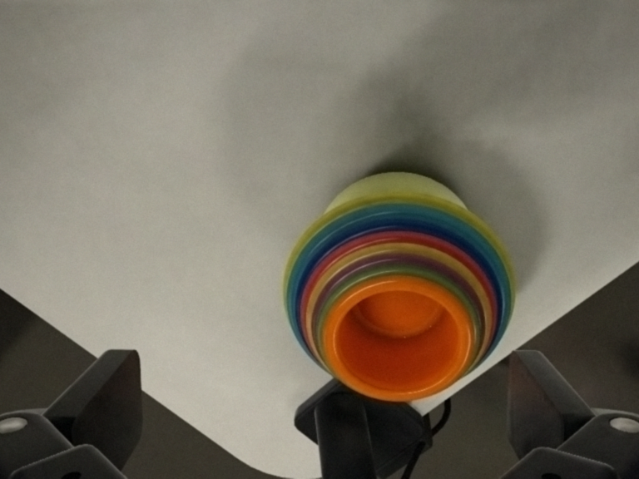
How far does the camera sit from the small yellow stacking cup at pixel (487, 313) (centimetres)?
22 cm
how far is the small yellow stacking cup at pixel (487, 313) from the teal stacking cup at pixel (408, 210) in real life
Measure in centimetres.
4 cm
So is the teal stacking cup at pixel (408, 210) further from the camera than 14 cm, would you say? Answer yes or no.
Yes
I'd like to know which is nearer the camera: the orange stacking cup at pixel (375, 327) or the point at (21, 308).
The orange stacking cup at pixel (375, 327)
